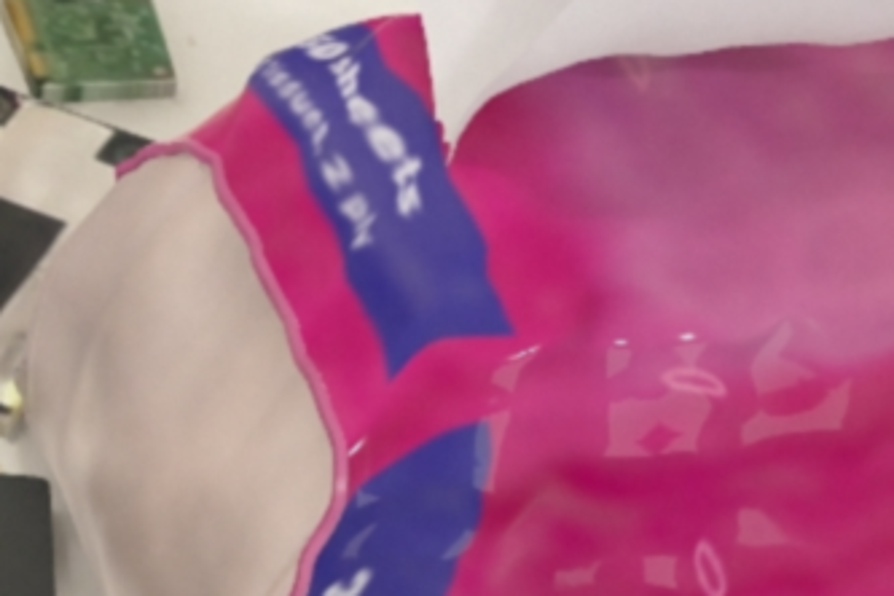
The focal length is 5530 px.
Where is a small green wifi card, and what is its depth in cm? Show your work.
Location: (79, 44)
Opposite edges: (11, 47), (166, 39)
Size in pixels = √((166 - 11)² + (47 - 39)²) = 155 px
Real size ≈ 2.7 cm
Depth = focal length × real size / size in pixels = 5530 × 2.7 / 155 = 96.3 cm
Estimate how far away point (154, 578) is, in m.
0.81
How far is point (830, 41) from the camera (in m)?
0.79
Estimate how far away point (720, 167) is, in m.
0.80
